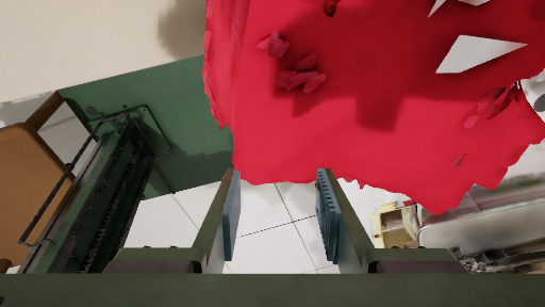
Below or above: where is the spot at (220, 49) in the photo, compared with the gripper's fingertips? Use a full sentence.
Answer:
The spot at (220, 49) appears above the gripper's fingertips in the photo.
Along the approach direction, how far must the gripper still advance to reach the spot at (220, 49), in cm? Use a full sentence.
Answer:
In the pointing direction, the distance still to close between the jaws and the spot at (220, 49) is 14.9 centimetres.
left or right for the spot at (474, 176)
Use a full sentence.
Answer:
To center on the spot at (474, 176), the arm must translate right.
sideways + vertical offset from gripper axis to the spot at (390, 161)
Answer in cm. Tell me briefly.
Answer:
Go 10.5 centimetres right and 3.4 centimetres down.
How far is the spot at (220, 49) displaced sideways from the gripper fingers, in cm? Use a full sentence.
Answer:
The TCP must translate sideways to align with the spot at (220, 49), by 4.9 centimetres left.
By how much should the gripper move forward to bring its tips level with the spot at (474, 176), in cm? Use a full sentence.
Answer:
Along the tool axis, the spot at (474, 176) sits beyond the tool tip by 13.1 centimetres.
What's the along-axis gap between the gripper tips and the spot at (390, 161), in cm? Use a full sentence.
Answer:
The spot at (390, 161) lies ahead of the gripper tips, along the gripper axis, by 12.8 centimetres.
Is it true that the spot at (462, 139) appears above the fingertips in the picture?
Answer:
Yes.
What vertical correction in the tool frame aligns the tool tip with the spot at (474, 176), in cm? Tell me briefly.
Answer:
The gripper should go 5.0 centimetres down.
